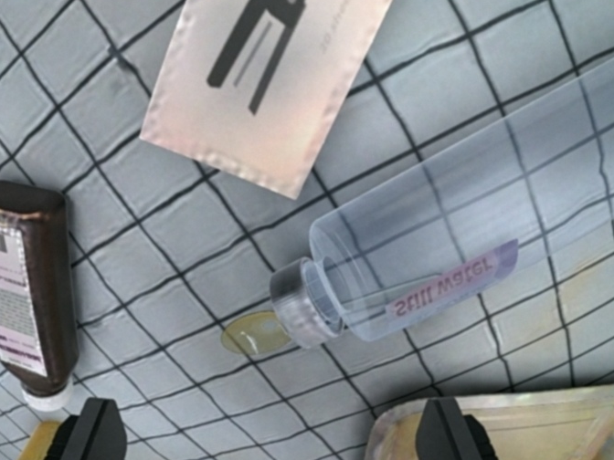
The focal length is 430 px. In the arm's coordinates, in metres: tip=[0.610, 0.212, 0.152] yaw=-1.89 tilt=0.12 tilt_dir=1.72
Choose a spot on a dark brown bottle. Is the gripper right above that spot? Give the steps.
Dark brown bottle: pixel (20, 274)
Going straight down, the gripper lands at: (297, 224)
Error right in the picture ≈ -0.147 m
Error up in the picture ≈ -0.017 m
Picture right, in the arm's axes = (cos(yaw), sin(yaw)) = (cos(-1.89), sin(-1.89)) = (-0.314, -0.949)
Picture up, in the arm's axes = (-sin(yaw), cos(yaw)) = (0.949, -0.314)
Move = error right × picture right + error up × picture up = -0.147 × (-0.314, -0.949) + (-0.017) × (0.949, -0.314) = (0.030, 0.145) m
New position = tip + move = (0.610, 0.212) + (0.030, 0.145) = (0.640, 0.357) m
Length of the move = √(0.030² + 0.145²) = 0.148 m
Lined up (within 0.02 m)? 0.148 ≥ 0.02, so no
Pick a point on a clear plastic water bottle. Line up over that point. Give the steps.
Clear plastic water bottle: pixel (579, 136)
Going straight down, the gripper lands at: (297, 224)
Error right in the picture ≈ 0.108 m
Error up in the picture ≈ 0.071 m
Picture right, in the arm's axes = (cos(yaw), sin(yaw)) = (cos(-1.89), sin(-1.89)) = (-0.314, -0.949)
Picture up, in the arm's axes = (-sin(yaw), cos(yaw)) = (0.949, -0.314)
Move = error right × picture right + error up × picture up = 0.108 × (-0.314, -0.949) + 0.071 × (0.949, -0.314) = (0.033, -0.125) m
New position = tip + move = (0.610, 0.212) + (0.033, -0.125) = (0.643, 0.087) m
Length of the move = √(0.033² + (-0.125)²) = 0.129 m
Already lined up (within 0.02 m)? 0.129 ≥ 0.02, so no
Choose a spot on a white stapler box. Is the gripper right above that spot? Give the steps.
White stapler box: pixel (273, 98)
Going straight down, the gripper lands at: (297, 224)
Error right in the picture ≈ -0.006 m
Error up in the picture ≈ 0.074 m
Picture right, in the arm's axes = (cos(yaw), sin(yaw)) = (cos(-1.89), sin(-1.89)) = (-0.314, -0.949)
Picture up, in the arm's axes = (-sin(yaw), cos(yaw)) = (0.949, -0.314)
Move = error right × picture right + error up × picture up = -0.006 × (-0.314, -0.949) + 0.074 × (0.949, -0.314) = (0.072, -0.018) m
New position = tip + move = (0.610, 0.212) + (0.072, -0.018) = (0.682, 0.194) m
Length of the move = √(0.072² + (-0.018)²) = 0.074 m
Lined up (within 0.02 m)? 0.074 ≥ 0.02, so no
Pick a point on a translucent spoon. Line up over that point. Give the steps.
Translucent spoon: pixel (239, 331)
Going straight down, the gripper lands at: (297, 224)
Error right in the picture ≈ -0.032 m
Error up in the picture ≈ -0.069 m
Picture right, in the arm's axes = (cos(yaw), sin(yaw)) = (cos(-1.89), sin(-1.89)) = (-0.314, -0.949)
Picture up, in the arm's axes = (-sin(yaw), cos(yaw)) = (0.949, -0.314)
Move = error right × picture right + error up × picture up = -0.032 × (-0.314, -0.949) + (-0.069) × (0.949, -0.314) = (-0.055, 0.052) m
New position = tip + move = (0.610, 0.212) + (-0.055, 0.052) = (0.555, 0.264) m
Length of the move = √((-0.055)² + 0.052²) = 0.076 m
Already lined up (within 0.02 m)? 0.076 ≥ 0.02, so no
